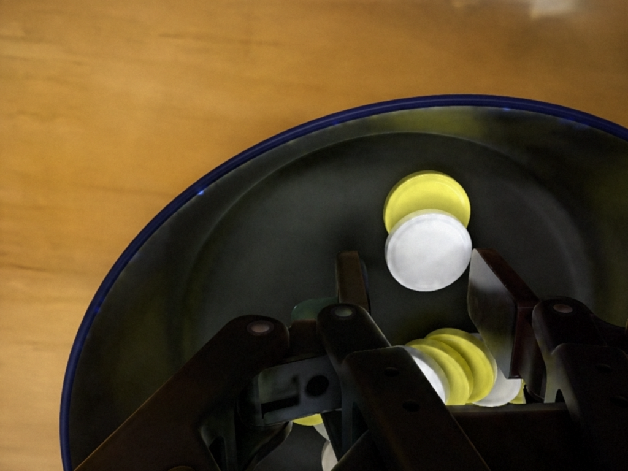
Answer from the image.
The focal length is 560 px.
<question>For this image, determine the depth of the white disc @ column 437, row 240. (in mm) Digits only.</question>
<answer>172</answer>
<question>Report the depth value at the point at column 359, row 79. (in mm) Digits only.</question>
<answer>167</answer>
<question>How far does the point at column 416, row 242 lie from the point of view of this shot in mm? Digits only.</question>
<answer>171</answer>
